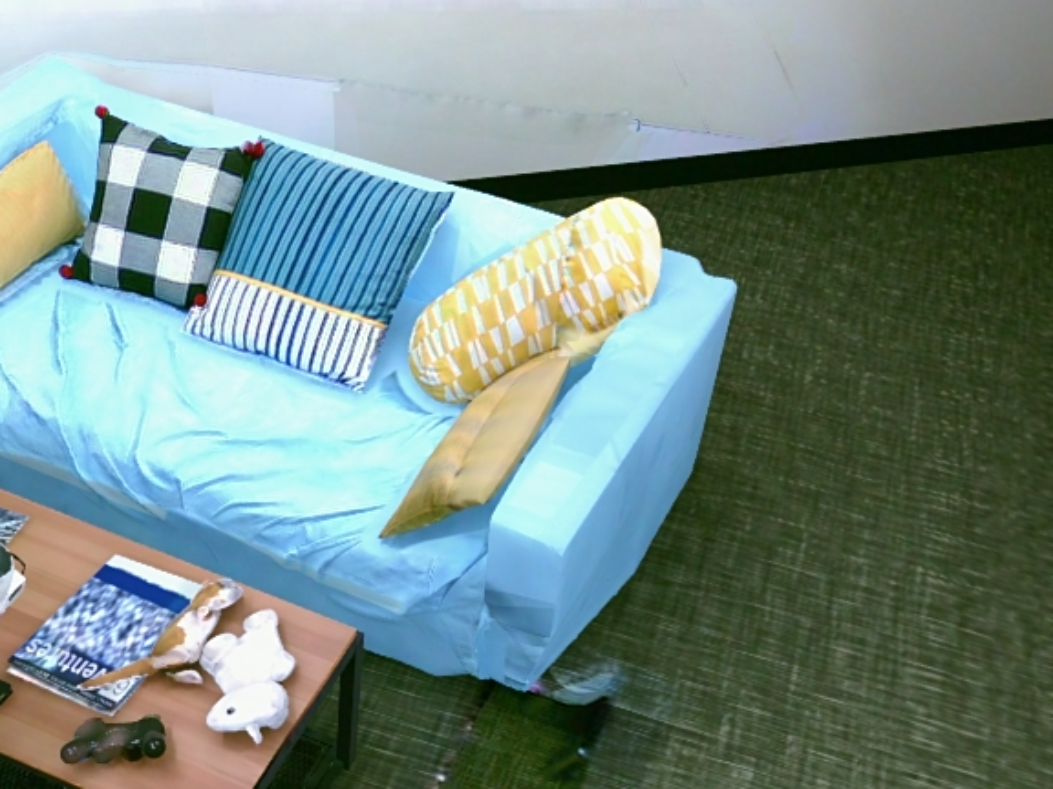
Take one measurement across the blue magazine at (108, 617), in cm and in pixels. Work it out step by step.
Physical size: about 26.5 cm
Edge pixels: (61, 686), (146, 564)
Size in pixels = sqrt((146 - 61)^2 + (686 - 564)^2) = 149 px
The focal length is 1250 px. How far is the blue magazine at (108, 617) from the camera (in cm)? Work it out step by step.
Depth = focal length * physical size / size in pixels = 1250 * 26.5 / 149 = 222.3 cm
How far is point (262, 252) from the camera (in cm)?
272.0
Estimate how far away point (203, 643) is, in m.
2.133
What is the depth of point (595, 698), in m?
2.722
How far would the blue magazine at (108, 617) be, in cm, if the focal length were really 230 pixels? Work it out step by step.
Depth = focal length * physical size / size in pixels = 230 * 26.5 / 149 = 40.9 cm
